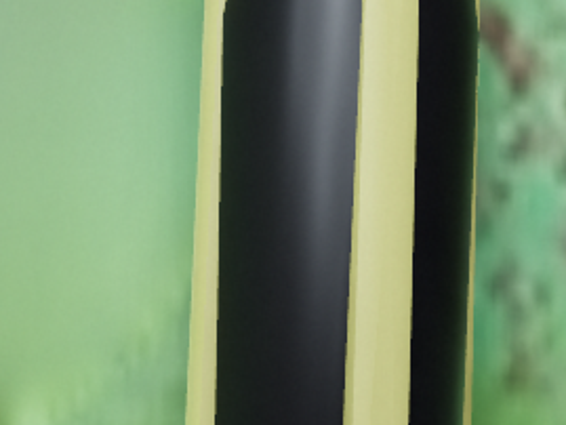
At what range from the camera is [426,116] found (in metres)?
0.120

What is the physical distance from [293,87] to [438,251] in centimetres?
2.0

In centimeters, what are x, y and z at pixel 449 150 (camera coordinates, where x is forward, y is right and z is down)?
(12.2, 1.5, -0.6)

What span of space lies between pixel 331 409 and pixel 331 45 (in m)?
0.032

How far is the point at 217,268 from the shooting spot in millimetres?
124

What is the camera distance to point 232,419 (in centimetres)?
12.1

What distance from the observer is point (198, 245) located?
12.6cm

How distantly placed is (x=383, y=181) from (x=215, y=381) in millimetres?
24

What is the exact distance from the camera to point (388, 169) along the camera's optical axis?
0.386ft

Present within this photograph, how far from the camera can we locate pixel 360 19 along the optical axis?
0.389ft

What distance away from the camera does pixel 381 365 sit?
116mm

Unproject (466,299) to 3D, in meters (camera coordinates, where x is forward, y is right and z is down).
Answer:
(0.126, 0.017, 0.008)

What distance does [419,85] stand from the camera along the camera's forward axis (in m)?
0.120

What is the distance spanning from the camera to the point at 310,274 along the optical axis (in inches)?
4.63

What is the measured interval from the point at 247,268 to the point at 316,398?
0.013 meters

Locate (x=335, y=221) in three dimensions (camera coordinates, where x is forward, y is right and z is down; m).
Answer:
(0.118, 0.005, 0.001)

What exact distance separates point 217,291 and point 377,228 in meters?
0.017
